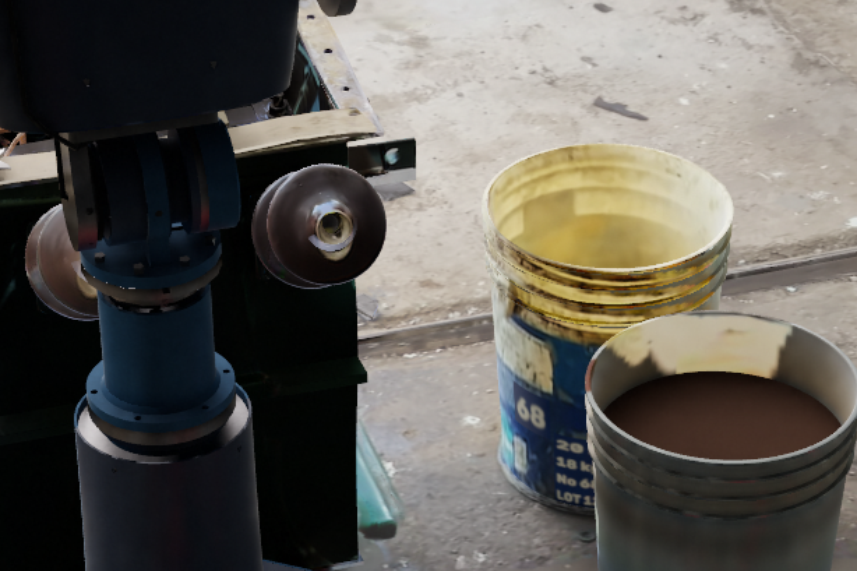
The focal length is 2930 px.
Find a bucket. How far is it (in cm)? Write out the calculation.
Position in the image: (744, 490)
Opposite edges: (595, 509), (840, 509)
Span in pixels = 840 - 595 = 245 px
True span ~ 27.0 cm
Depth = focal length * true span / span in pixels = 2930 * 27.0 / 245 = 322.9 cm
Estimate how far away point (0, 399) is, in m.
3.190
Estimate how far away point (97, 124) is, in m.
2.431
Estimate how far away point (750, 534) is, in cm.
317.1
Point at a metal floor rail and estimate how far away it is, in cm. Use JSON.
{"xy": [750, 285], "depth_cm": 409.3}
